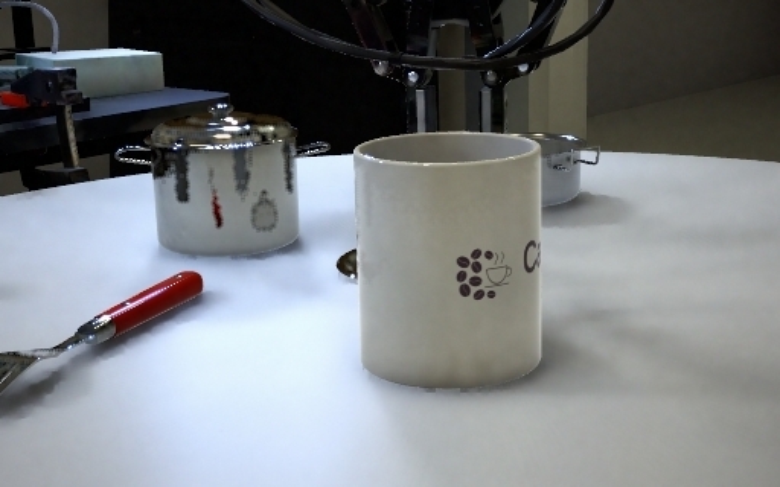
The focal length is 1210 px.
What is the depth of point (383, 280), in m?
0.511
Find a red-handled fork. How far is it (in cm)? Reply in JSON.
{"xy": [133, 317], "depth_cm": 59.3}
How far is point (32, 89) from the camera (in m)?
1.017
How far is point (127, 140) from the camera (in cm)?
115.3
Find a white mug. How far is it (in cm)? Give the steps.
Location: (419, 306)
Edge pixels: (356, 261), (540, 261)
Size in the image = 540 − 356 = 184 px
Real size ≈ 7.9 cm
Distance = focal length × real size / size in the image = 1210 × 7.9 / 184 = 52.0 cm
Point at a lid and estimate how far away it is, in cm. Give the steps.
Location: (189, 136)
Edge pixels: (158, 126), (290, 126)
Size in the image = 290 − 158 = 132 px
Real size ≈ 8.1 cm
Distance = focal length × real size / size in the image = 1210 × 8.1 / 132 = 74.2 cm
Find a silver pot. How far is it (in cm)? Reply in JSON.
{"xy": [221, 190], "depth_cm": 71.8}
